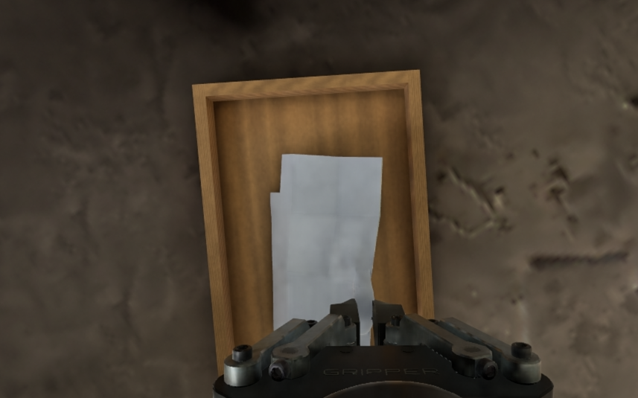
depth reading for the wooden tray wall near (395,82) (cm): 27.8
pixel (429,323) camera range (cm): 14.0
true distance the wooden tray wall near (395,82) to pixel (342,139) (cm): 5.3
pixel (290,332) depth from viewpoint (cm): 13.7
